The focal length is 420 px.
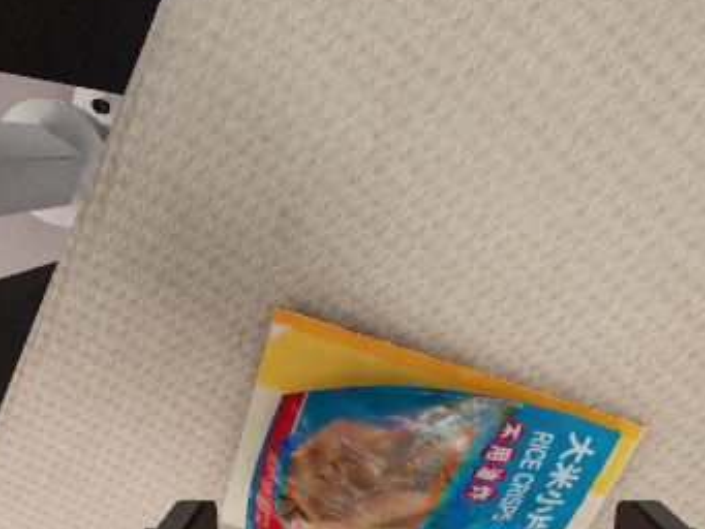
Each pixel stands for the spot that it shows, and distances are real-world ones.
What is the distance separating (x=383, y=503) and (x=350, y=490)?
19mm

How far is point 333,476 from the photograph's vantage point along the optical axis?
0.699 feet

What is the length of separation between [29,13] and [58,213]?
1.410ft

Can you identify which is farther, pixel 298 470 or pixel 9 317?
pixel 9 317

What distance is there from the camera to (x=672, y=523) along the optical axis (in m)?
0.072

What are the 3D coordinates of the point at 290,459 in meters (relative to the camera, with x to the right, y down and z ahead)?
(-0.032, 0.105, 0.220)

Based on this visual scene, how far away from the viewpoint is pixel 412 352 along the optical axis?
22.3cm

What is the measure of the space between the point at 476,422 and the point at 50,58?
366 millimetres

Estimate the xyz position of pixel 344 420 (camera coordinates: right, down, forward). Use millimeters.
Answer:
(-3, 82, 216)

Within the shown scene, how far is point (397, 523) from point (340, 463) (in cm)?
4.7

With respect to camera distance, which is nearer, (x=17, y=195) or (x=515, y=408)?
(x=515, y=408)

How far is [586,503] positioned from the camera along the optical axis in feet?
0.744

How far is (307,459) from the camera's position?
0.714 feet

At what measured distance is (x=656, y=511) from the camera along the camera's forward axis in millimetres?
75

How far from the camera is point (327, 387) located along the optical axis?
0.764 feet

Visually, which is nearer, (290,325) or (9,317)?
(290,325)

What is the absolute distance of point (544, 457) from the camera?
0.210m
